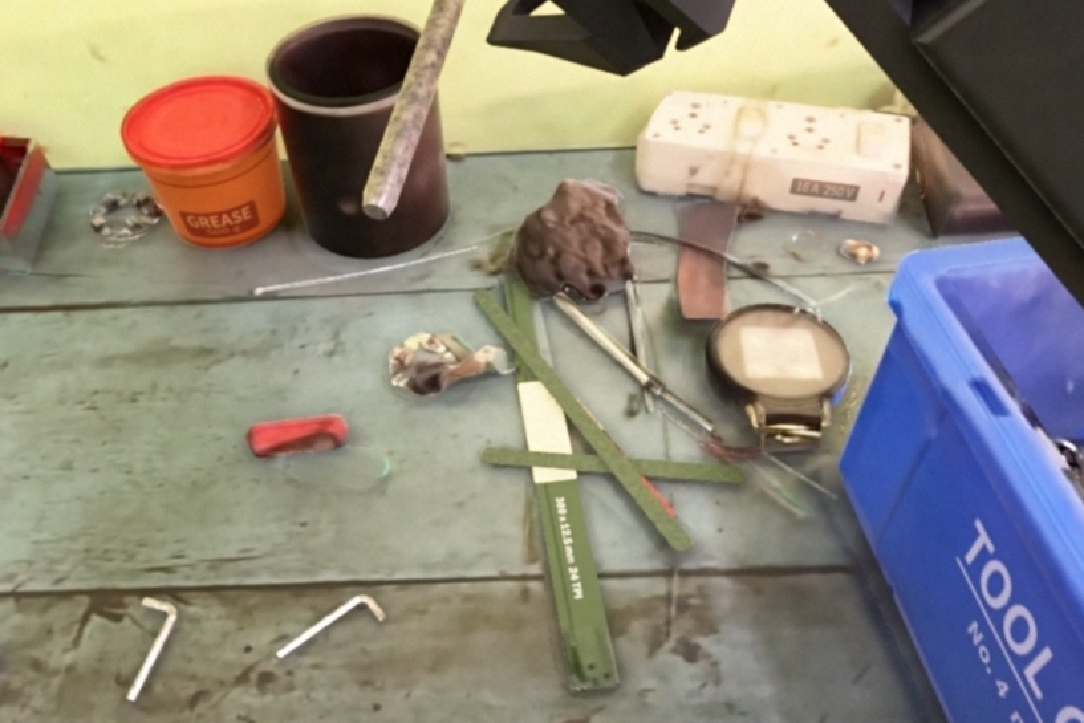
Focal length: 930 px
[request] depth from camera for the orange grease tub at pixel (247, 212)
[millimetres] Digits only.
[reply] 734
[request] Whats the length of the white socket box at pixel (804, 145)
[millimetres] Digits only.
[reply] 203
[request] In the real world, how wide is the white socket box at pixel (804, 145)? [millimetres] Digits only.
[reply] 88
